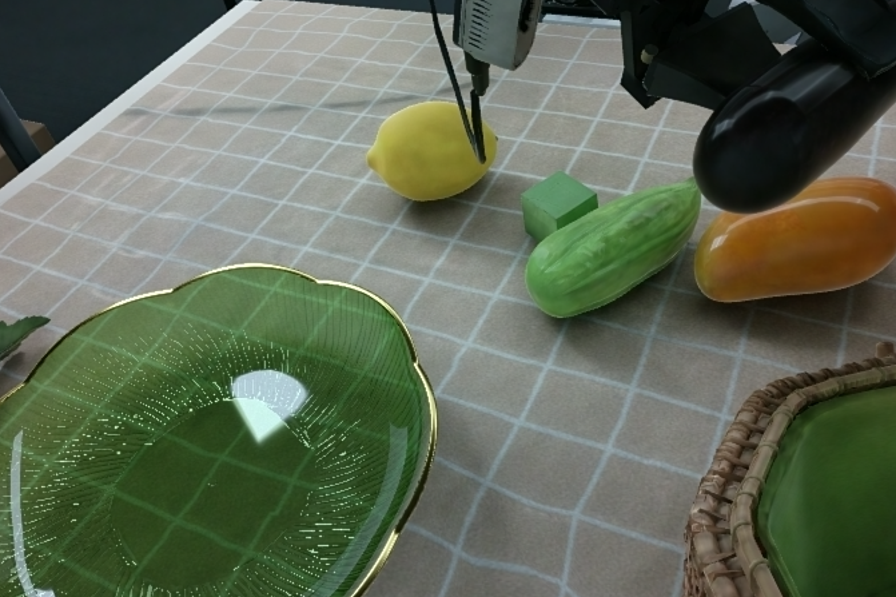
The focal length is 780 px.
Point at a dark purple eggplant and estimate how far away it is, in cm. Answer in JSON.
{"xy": [760, 127], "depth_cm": 24.4}
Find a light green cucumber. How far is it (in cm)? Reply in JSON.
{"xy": [564, 281], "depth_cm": 42.4}
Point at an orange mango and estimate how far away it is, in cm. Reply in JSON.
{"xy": [859, 241], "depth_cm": 40.2}
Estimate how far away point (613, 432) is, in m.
0.395
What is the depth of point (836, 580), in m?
0.292
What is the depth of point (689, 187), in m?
0.466
